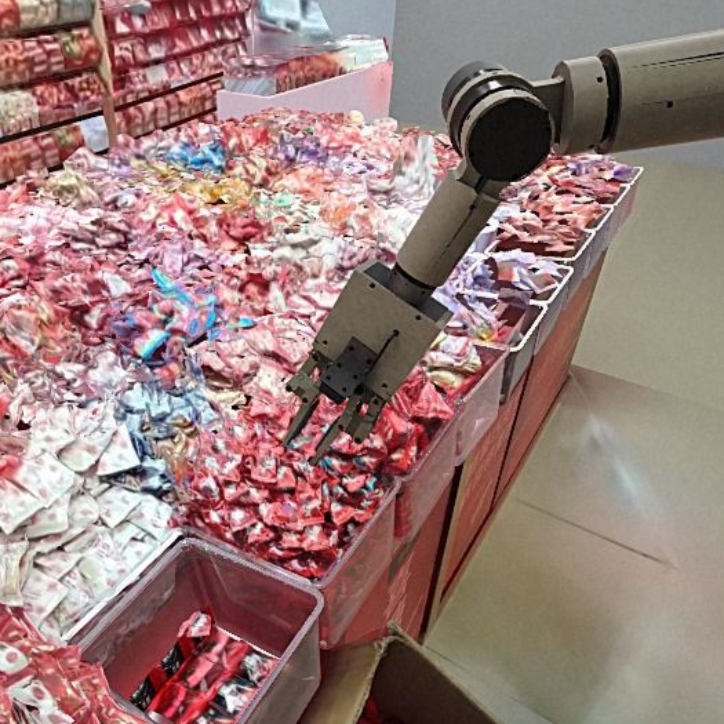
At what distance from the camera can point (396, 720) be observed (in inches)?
32.75

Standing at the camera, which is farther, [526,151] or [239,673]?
[239,673]

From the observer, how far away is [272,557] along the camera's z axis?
2.184 ft

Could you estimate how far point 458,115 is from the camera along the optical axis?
17.82 inches

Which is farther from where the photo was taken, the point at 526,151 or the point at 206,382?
the point at 206,382

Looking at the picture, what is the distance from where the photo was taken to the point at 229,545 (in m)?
0.677

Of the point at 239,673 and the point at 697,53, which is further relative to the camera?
the point at 239,673

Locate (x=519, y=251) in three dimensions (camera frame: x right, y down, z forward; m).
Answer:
(0.314, -0.227, 1.360)

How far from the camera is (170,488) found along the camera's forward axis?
28.98 inches

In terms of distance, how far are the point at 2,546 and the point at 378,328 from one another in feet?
1.519

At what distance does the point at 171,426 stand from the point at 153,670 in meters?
0.298

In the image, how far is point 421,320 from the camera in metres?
0.480

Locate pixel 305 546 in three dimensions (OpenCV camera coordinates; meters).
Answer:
(-0.066, 0.202, 0.659)

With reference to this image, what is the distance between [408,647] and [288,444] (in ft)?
1.116

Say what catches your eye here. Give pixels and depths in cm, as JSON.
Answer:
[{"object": "brown cardboard box", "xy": [406, 683], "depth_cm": 78.9}]

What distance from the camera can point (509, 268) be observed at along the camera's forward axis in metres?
1.278

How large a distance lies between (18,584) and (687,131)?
2.309ft

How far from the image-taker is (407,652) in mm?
760
